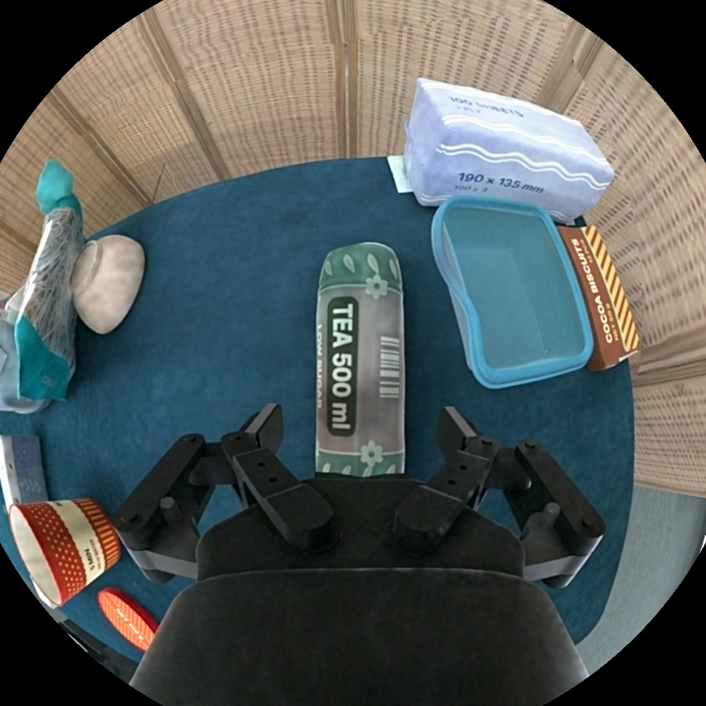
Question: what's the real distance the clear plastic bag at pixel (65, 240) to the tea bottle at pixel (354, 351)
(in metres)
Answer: 0.302 m

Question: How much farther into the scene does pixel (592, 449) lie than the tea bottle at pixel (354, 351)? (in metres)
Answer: 0.032 m

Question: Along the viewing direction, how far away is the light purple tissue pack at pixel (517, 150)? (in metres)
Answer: 0.150 m

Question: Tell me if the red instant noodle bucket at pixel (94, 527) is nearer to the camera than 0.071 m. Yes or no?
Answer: no

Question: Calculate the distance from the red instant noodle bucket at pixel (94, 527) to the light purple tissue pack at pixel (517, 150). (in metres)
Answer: 0.535 m

